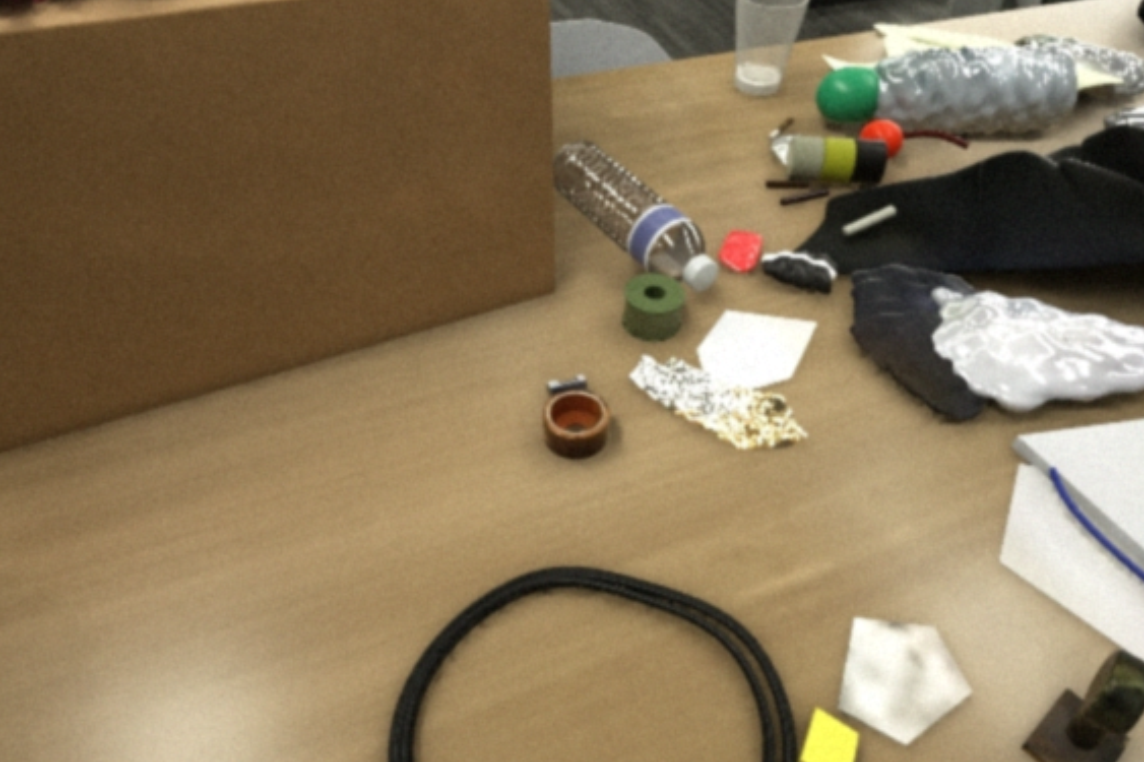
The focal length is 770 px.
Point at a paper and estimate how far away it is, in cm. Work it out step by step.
Position in the image: (769, 346)
Endpoints: (699, 345), (800, 359)
Size in the image = sqrt((800 - 699)^2 + (359 - 345)^2) = 102 px
Physical size: about 8.3 cm
Distance from the camera = focal length * physical size / size in the image = 770 * 8.3 / 102 = 62.7 cm
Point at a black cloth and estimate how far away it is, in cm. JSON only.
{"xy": [1008, 202], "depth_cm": 71.3}
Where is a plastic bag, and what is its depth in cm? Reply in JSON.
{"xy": [1079, 360], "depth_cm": 59.5}
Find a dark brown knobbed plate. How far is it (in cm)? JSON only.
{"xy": [1094, 740], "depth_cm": 40.9}
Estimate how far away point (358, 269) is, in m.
0.571
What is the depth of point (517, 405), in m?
0.585
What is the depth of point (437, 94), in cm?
51.4
